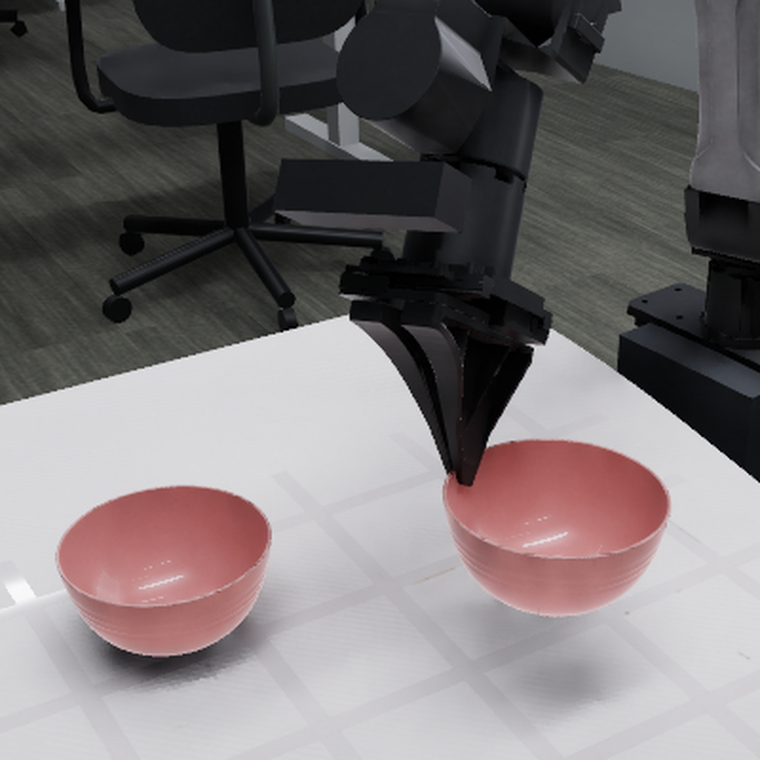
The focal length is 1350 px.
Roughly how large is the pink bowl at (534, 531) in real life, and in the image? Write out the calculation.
Real size ≈ 10.6 cm
Edge pixels: (448, 528), (665, 528)
Size in pixels = 665 - 448 = 217 px
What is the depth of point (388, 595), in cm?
79.3
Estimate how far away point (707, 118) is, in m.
0.96
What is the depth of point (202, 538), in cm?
79.6
